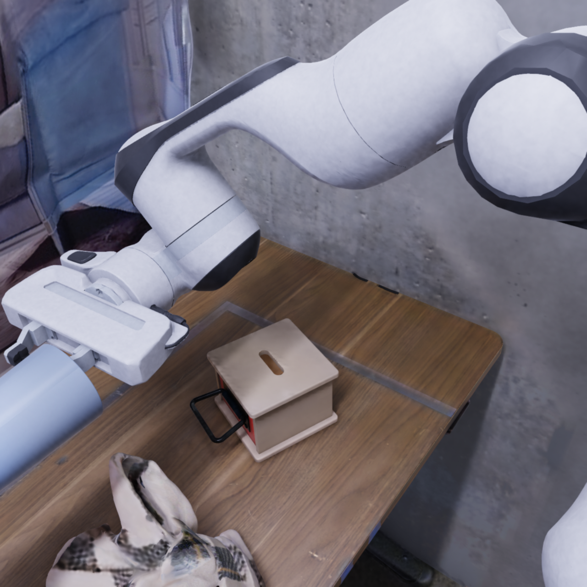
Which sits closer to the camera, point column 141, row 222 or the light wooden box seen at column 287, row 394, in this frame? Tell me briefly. The light wooden box seen at column 287, row 394 is in front.
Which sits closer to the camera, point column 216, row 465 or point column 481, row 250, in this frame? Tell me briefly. Point column 216, row 465 is in front.
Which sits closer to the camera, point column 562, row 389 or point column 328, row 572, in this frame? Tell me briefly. Point column 328, row 572 is in front.
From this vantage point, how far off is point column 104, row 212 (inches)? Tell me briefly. It's 45.8 inches away.
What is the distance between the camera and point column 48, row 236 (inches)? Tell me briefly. Roughly 41.3 inches.
